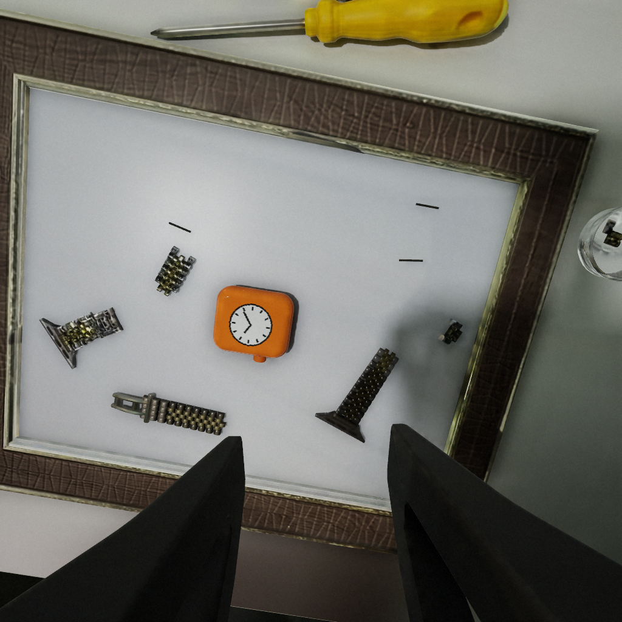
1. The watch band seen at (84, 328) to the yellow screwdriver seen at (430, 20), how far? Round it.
23 centimetres
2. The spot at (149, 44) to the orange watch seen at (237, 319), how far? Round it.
13 centimetres
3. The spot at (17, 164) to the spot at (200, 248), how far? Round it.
10 centimetres
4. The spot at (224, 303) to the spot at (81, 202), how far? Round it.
9 centimetres
